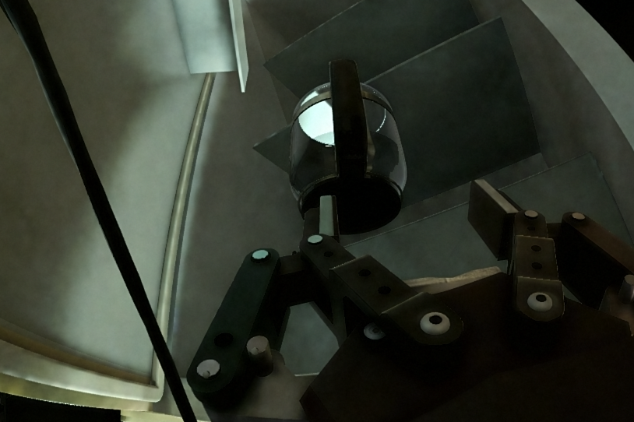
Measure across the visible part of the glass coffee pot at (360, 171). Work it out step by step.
Physical size: about 13.3 cm
Edge pixels: (289, 147), (401, 147)
Size in the image = 401 - 289 = 112 px
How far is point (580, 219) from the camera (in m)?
0.11
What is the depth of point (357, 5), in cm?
57.9
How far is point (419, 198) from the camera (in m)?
0.70
